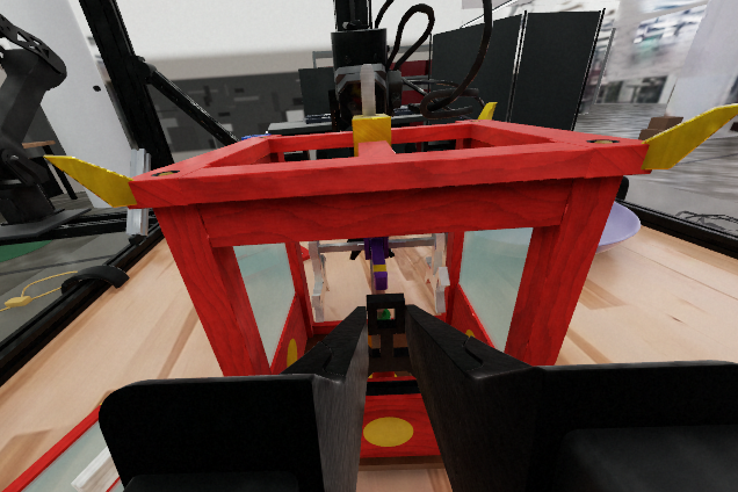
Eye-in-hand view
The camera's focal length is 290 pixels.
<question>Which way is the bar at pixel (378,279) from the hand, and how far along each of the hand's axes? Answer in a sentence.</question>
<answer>The hand-frame displacement from the fingertips to the bar at pixel (378,279) is 2 mm left, 10 mm up and 16 mm forward.</answer>
